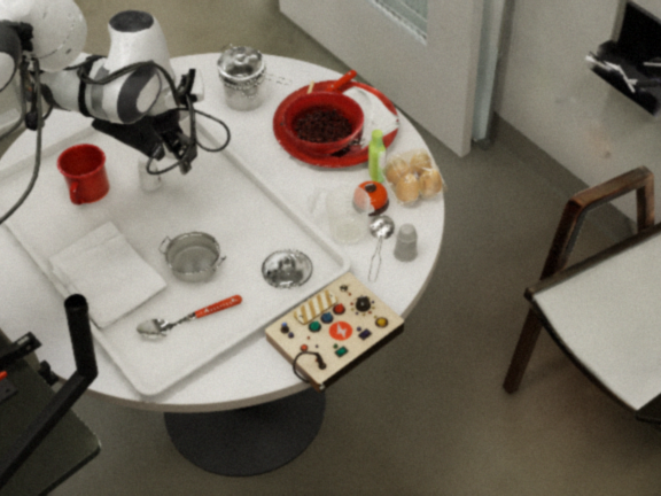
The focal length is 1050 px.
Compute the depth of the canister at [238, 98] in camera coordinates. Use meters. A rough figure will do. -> 2.2 m
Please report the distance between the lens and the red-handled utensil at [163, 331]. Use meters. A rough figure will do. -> 1.8 m
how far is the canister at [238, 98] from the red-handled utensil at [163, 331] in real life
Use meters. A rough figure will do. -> 0.6 m
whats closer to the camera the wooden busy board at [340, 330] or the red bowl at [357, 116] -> the wooden busy board
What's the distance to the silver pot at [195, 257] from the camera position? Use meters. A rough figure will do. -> 1.9 m
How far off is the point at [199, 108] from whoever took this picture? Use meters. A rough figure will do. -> 2.2 m
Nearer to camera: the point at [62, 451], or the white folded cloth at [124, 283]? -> the point at [62, 451]
